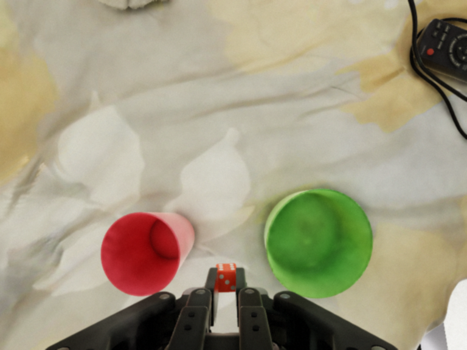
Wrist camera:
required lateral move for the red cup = left
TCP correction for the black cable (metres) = 0.168 right / 0.235 up
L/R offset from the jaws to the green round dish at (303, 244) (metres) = 0.093 right
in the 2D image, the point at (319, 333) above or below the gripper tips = below
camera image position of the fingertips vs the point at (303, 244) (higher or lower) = lower
